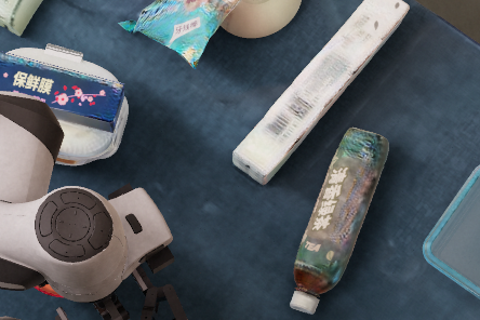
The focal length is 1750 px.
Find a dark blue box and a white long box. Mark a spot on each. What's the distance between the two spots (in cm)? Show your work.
Dark blue box: at (85, 109), depth ≈ 195.9 cm
White long box: at (270, 137), depth ≈ 204.4 cm
Offset across the image ≈ 20.8 cm
Depth offset = 204.4 - 195.9 = 8.5 cm
Total distance = √(offset across the image² + depth offset²) = √(20.8² + 8.5²) = 22.5 cm
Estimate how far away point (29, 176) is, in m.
1.656
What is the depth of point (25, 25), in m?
2.124
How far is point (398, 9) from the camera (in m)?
2.086
